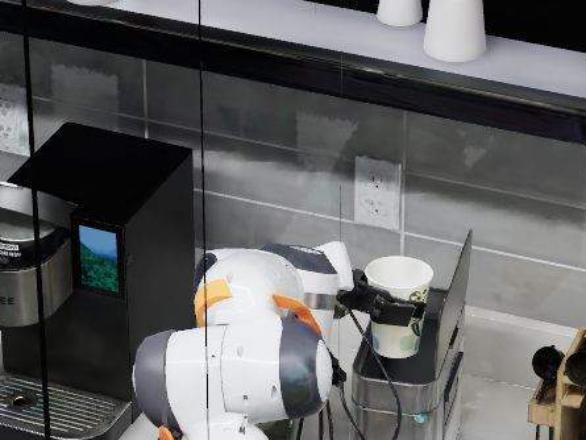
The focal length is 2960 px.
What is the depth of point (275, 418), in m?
3.234
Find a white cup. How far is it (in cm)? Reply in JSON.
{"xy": [466, 24], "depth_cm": 369.9}
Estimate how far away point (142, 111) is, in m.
4.274
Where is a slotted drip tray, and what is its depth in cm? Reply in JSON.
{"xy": [87, 422], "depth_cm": 409.1}
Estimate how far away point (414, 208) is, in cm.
419.6
